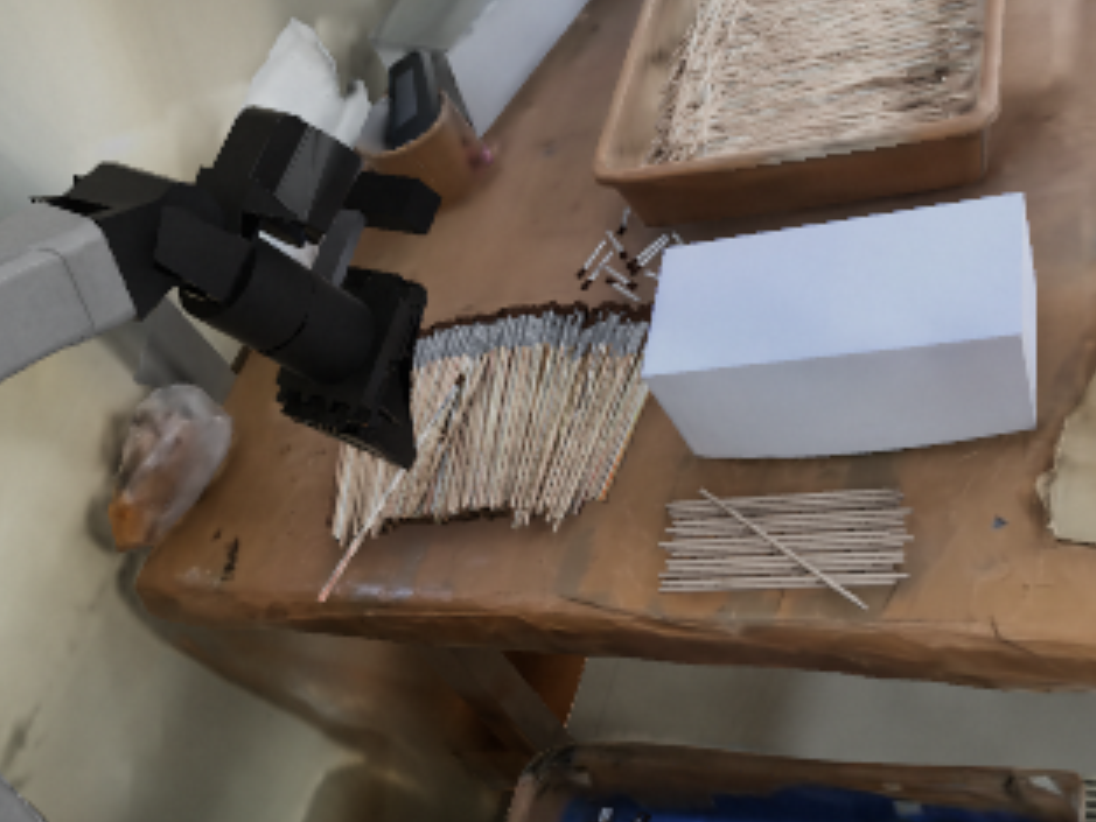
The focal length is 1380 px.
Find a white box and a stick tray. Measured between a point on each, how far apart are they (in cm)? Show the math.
White box: at (779, 376), depth ≈ 83.3 cm
Stick tray: at (772, 92), depth ≈ 108.3 cm
Gap across the image ≈ 24.3 cm
Depth gap = 108.3 − 83.3 = 25.0 cm
Distance = √(gap across the image² + depth gap²) = √(24.3² + 25.0²) = 34.9 cm
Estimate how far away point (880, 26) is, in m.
1.072
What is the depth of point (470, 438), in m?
0.994
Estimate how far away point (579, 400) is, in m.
0.988
